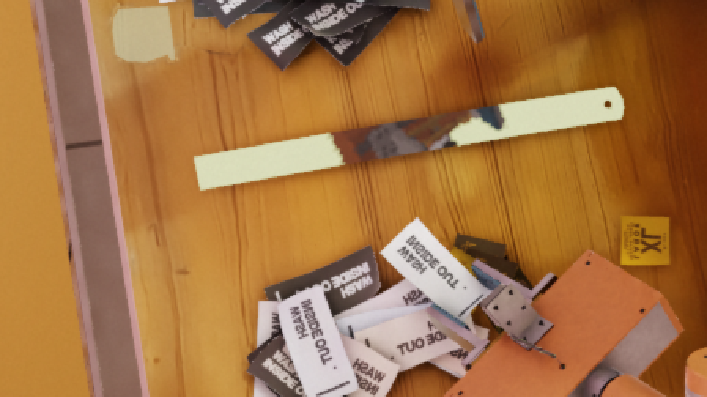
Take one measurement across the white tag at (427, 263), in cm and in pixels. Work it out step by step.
True size: about 8.2 cm
Endpoints: (397, 234), (473, 308)
Size in the image = sqrt((473 - 397)^2 + (308 - 234)^2) = 106 px
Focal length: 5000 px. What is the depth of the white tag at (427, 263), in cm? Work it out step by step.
Depth = focal length * true size / size in the image = 5000 * 8.2 / 106 = 386.8 cm
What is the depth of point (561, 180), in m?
3.873
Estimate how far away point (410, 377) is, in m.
3.815
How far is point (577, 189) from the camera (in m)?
3.872
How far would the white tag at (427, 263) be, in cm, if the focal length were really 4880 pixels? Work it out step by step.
Depth = focal length * true size / size in the image = 4880 * 8.2 / 106 = 377.5 cm
